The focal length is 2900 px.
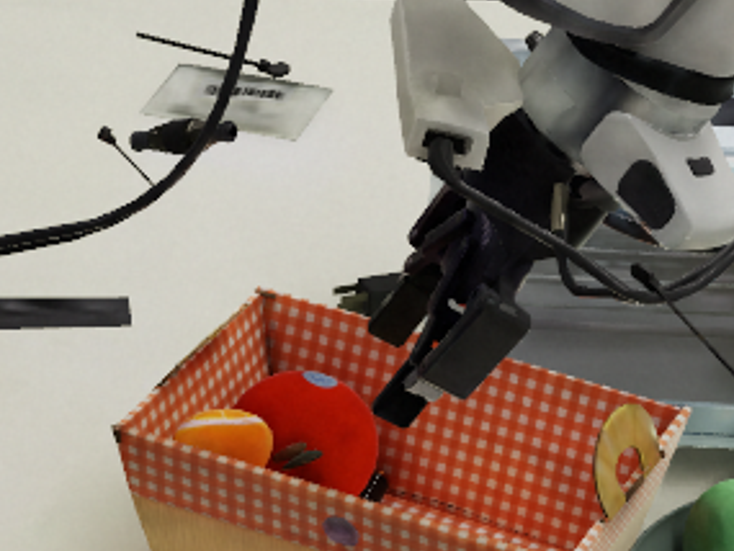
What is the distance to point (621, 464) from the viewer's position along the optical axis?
1606mm

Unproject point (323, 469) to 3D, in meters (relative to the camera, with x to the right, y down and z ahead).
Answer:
(-0.024, 0.108, 1.609)

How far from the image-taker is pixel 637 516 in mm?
1582

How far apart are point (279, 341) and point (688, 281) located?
41.5 centimetres

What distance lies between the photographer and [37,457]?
5.550ft

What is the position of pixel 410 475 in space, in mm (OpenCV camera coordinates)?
(25, 114, 1660)

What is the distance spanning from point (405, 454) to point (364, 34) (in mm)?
676

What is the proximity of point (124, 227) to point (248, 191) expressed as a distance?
0.341ft

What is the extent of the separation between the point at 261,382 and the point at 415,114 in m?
0.344

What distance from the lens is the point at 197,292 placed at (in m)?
1.881

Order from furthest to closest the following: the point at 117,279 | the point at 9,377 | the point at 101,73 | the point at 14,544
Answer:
the point at 101,73, the point at 117,279, the point at 9,377, the point at 14,544

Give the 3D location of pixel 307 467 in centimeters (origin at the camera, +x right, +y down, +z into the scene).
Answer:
(-3.3, 10.7, 160.9)

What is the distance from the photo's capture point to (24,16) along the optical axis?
2.259 meters

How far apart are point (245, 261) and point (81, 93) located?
0.282 meters

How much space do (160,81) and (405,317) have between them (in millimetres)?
703

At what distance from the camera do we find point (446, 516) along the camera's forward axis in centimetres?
165.1

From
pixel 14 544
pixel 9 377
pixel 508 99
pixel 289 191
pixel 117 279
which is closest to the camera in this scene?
pixel 508 99

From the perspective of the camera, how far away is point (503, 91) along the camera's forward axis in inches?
54.08

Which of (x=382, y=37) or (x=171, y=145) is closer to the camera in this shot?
(x=171, y=145)

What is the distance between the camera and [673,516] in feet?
5.282

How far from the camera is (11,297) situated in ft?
6.099
